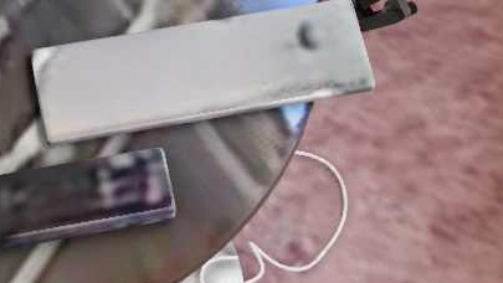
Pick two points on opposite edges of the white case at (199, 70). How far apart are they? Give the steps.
Actual span ≈ 22.8 cm
Endpoints: (38, 98), (363, 42)
Span in the image = √((363 − 38)² + (98 − 42)²) = 330 px
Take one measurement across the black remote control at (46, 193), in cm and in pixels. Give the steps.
Actual span ≈ 5.0 cm
Endpoints: (42, 167), (55, 240)
Span in the image = √((55 − 42)² + (240 − 167)²) = 74 px
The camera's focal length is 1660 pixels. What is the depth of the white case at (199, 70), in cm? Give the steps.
Depth = focal length × actual span / span in the image = 1660 × 22.8 / 330 = 114.7 cm
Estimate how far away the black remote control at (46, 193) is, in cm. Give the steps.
Depth = focal length × actual span / span in the image = 1660 × 5.0 / 74 = 112.2 cm
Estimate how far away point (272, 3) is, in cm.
117.9
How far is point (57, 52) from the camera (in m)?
1.147
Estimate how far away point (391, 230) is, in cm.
166.8
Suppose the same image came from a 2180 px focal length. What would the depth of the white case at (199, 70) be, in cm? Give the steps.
Depth = focal length × actual span / span in the image = 2180 × 22.8 / 330 = 150.6 cm
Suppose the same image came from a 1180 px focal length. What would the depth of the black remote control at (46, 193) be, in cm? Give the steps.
Depth = focal length × actual span / span in the image = 1180 × 5.0 / 74 = 79.7 cm
